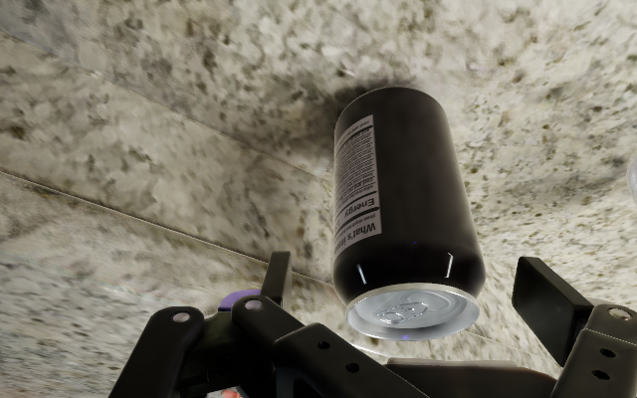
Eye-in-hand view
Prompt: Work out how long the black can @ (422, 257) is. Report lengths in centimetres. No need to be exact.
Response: About 13 centimetres

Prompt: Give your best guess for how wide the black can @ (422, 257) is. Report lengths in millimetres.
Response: About 61 millimetres

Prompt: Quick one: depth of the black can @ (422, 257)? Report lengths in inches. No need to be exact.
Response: About 6 inches

